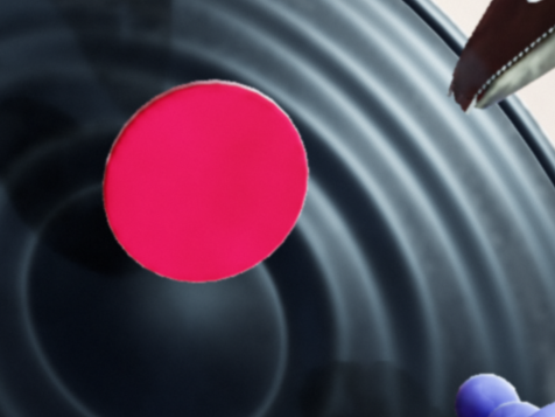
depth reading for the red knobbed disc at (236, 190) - 172 mm
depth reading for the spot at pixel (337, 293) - 223 mm
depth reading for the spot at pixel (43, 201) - 192 mm
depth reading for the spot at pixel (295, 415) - 199 mm
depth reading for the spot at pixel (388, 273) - 234 mm
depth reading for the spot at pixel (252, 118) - 167 mm
